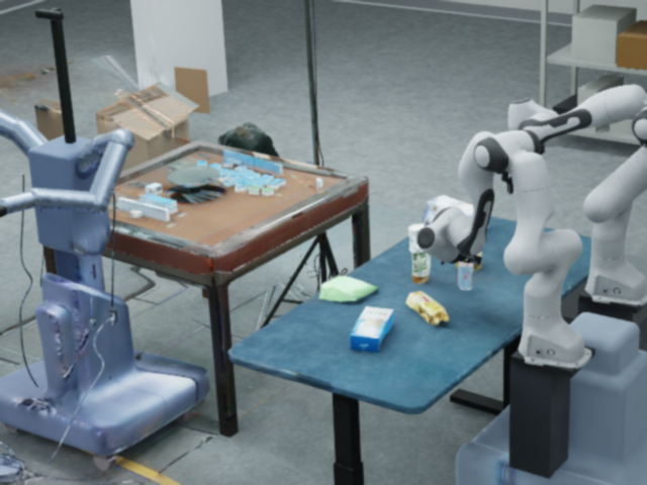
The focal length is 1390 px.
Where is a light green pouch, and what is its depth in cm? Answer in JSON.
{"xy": [330, 288], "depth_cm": 473.1}
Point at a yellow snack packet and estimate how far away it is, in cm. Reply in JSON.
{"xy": [431, 308], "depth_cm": 453.4}
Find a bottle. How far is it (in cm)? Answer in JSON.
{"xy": [421, 273], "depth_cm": 481.8}
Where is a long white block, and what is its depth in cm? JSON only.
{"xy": [156, 211], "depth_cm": 555.9}
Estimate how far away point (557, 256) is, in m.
4.14
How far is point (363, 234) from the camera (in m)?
5.91
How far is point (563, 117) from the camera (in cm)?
443.8
